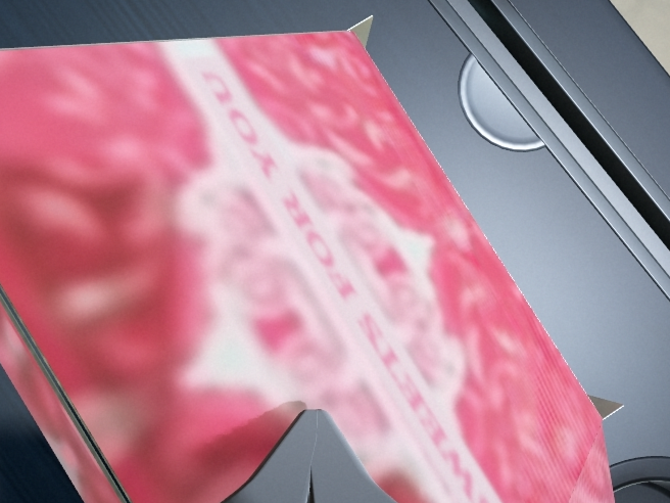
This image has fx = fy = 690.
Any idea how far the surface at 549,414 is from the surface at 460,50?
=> Approx. 17.4 centimetres
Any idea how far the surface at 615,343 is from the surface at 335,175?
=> Approx. 18.1 centimetres
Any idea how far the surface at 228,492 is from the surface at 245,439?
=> Approx. 1.0 centimetres
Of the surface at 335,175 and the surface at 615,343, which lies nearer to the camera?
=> The surface at 335,175
